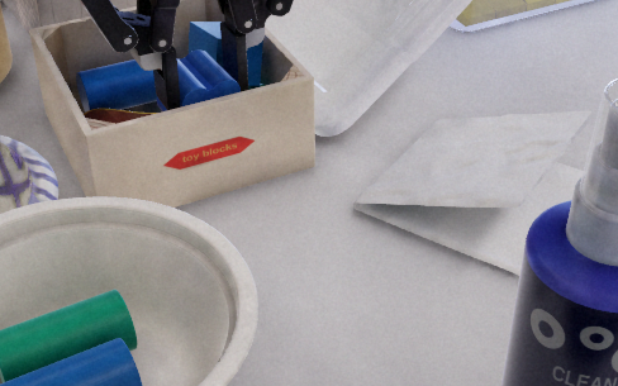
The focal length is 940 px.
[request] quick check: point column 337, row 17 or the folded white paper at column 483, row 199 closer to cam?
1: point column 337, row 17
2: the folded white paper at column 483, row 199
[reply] 2
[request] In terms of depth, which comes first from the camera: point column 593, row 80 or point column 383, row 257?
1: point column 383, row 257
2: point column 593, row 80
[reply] 1
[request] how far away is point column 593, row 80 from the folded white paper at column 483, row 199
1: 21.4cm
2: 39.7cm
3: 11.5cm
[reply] 1
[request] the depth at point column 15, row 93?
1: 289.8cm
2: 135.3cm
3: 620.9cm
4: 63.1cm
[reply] 4
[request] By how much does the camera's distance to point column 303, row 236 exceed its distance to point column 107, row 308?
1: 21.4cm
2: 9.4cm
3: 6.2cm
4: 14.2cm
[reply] 2
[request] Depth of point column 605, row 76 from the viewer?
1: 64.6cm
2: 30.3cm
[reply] 1
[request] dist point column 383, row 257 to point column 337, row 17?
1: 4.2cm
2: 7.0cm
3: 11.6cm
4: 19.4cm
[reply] 4
